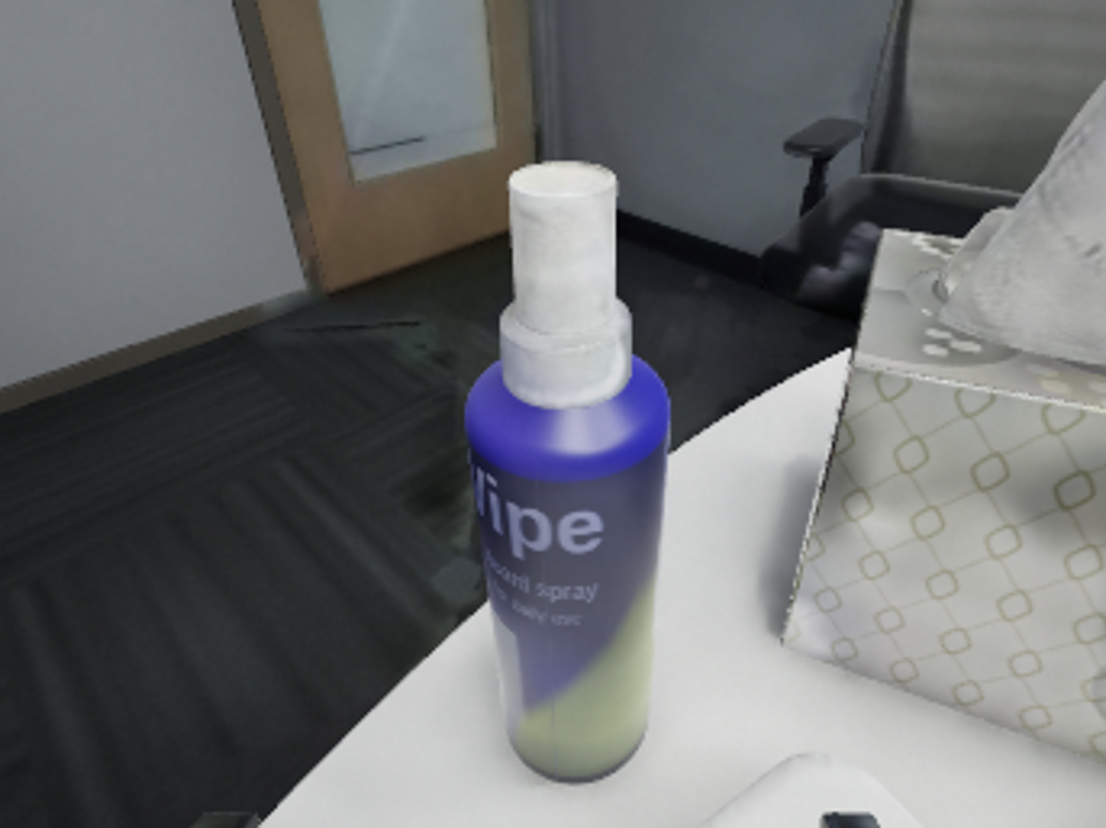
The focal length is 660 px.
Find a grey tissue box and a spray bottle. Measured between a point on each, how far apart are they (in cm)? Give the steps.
Grey tissue box: pixel (1033, 552), depth ≈ 19.0 cm
Spray bottle: pixel (585, 713), depth ≈ 18.9 cm
Gap in the image plane ≈ 13.6 cm
Depth gap = 19.0 − 18.9 = 0.1 cm
Distance = √(gap in the image plane² + depth gap²) = √(13.6² + 0.1²) = 13.6 cm
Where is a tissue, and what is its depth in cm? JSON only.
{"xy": [1097, 259], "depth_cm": 17.2}
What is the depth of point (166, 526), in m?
1.259
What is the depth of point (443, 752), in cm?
22.1
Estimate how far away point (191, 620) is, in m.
1.087
